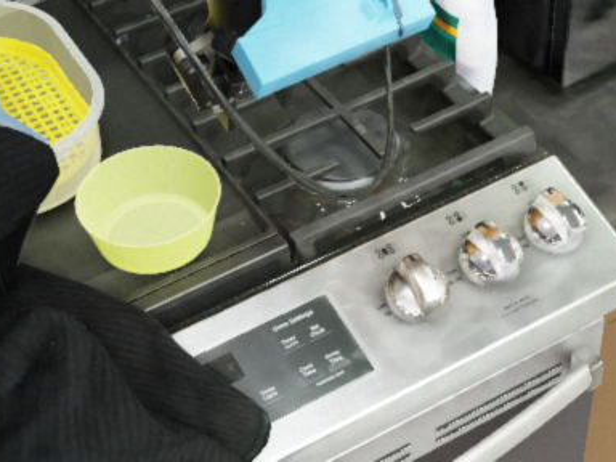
* **the stove knob seen at (551,214) to point (177,310) dist:** 32 cm
* **closer one (point (425,85), point (87,459)):** Point (87,459)
* **the stove knob seen at (551,214) range from camera:** 112 cm
* **more distant: point (475,440) or point (177,310):** Point (475,440)
* **point (400,289) to the yellow green bowl seen at (180,190) dist:** 21 cm
* **distance point (87,459) to point (602,238):** 47 cm
* **camera range to the yellow green bowl seen at (180,190):** 115 cm
* **nearest pick (point (544,437), point (400,289)):** Point (400,289)
